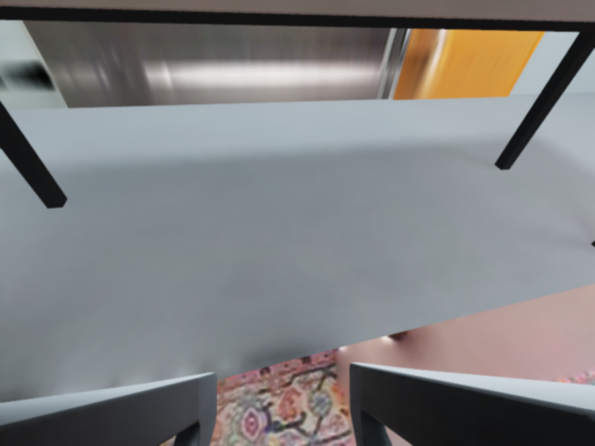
> which is nearer, the spot at (123, 418) or the spot at (370, 416)
The spot at (123, 418)
> i need the depth for the spot at (114, 406)
~40 mm
> Camera-to-spot at (183, 444) range?
~68 mm
> What is the depth value of the spot at (17, 409)?
~33 mm
> At what distance from the camera does the spot at (386, 395) appear?
~53 mm
